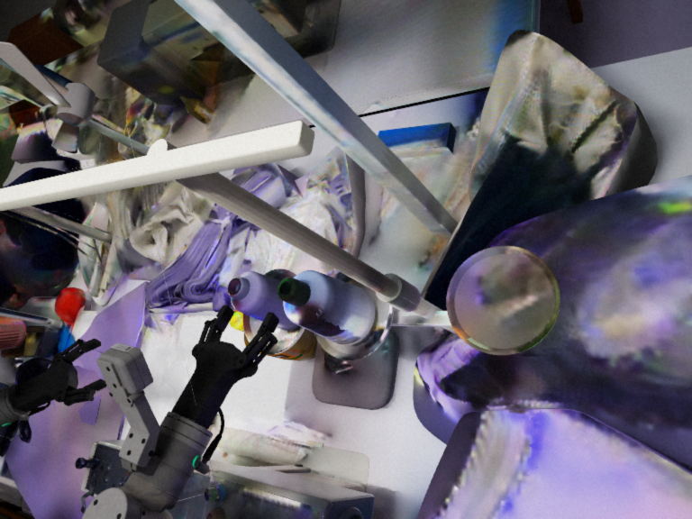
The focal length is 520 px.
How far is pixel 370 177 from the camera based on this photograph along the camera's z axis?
3.639ft

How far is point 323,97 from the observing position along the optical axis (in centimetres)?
59.2

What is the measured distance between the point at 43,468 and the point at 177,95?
3.377ft

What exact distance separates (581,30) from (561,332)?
1.49 m

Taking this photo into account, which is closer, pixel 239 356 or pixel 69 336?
pixel 239 356

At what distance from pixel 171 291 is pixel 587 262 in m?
0.94

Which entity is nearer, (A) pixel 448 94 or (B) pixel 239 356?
(B) pixel 239 356

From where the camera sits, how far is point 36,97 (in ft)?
5.88

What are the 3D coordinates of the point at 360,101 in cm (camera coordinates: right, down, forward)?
(3.2, -34.2, 112.3)

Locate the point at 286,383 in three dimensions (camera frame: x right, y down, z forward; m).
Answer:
(-0.113, 0.238, 0.997)

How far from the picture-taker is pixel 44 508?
1.25 metres

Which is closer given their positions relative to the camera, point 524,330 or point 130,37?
point 524,330

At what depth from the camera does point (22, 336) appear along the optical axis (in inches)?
54.50

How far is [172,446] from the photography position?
552mm

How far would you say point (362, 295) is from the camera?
64.0cm

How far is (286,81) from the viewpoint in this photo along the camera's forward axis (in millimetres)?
550

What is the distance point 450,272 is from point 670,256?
316mm
